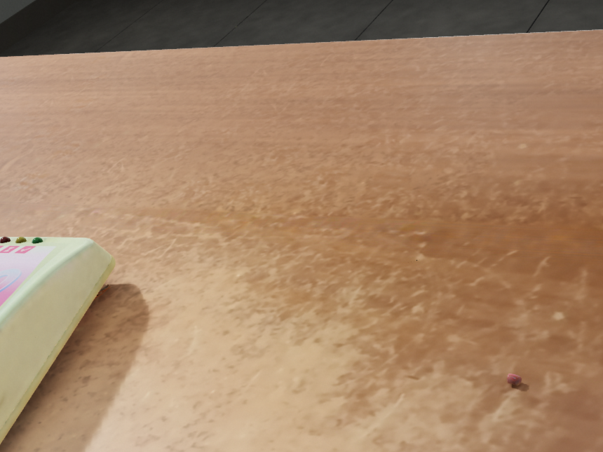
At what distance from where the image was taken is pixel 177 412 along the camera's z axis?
32.6cm

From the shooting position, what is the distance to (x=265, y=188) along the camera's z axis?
43.5 cm

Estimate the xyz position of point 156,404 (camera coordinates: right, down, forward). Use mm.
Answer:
(-50, 61, 332)

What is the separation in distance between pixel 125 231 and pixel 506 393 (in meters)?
0.211

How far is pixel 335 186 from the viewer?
1.374 feet

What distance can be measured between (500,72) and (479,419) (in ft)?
0.740

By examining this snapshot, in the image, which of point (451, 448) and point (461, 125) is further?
point (461, 125)

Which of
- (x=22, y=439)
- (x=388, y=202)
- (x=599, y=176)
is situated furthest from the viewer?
(x=388, y=202)

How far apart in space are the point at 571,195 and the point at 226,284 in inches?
5.41

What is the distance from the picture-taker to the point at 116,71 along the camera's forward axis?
61.3cm

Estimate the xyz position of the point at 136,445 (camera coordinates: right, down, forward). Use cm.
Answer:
(-5.4, 7.2, 31.8)

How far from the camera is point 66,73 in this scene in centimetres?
63.7

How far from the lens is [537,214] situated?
0.359 metres

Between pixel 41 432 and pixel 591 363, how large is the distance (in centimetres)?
18.7

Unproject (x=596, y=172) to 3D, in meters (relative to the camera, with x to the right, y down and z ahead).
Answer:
(0.114, -0.021, 0.371)

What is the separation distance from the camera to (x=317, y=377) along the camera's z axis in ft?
1.050

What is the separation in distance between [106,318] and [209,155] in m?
0.122

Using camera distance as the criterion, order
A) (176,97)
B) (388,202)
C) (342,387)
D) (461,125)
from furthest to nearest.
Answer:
(176,97)
(461,125)
(388,202)
(342,387)

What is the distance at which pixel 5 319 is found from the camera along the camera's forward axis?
334 millimetres

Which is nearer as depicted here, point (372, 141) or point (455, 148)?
point (455, 148)

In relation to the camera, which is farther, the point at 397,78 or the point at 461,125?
the point at 397,78

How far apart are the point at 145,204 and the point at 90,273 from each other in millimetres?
81

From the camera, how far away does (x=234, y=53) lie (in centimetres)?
58.1
